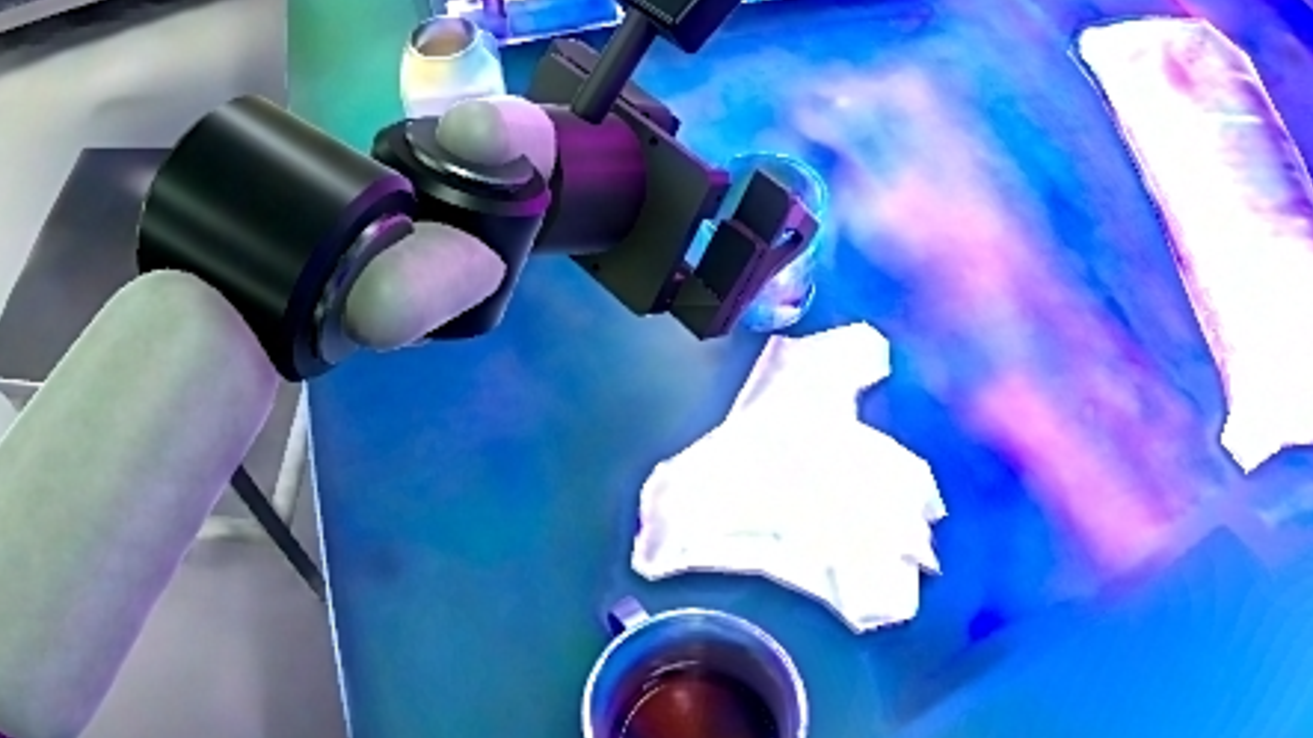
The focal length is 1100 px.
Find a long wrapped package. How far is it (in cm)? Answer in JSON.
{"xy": [1246, 232], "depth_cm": 58.3}
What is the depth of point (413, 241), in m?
0.29
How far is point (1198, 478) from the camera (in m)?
0.52
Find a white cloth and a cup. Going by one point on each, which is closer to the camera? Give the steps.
White cloth: pixel (792, 475), depth ≈ 50.5 cm
Cup: pixel (712, 730), depth ≈ 43.4 cm
Compare the depths: 43.4 < 50.5
Closer: cup
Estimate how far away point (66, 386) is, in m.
0.24
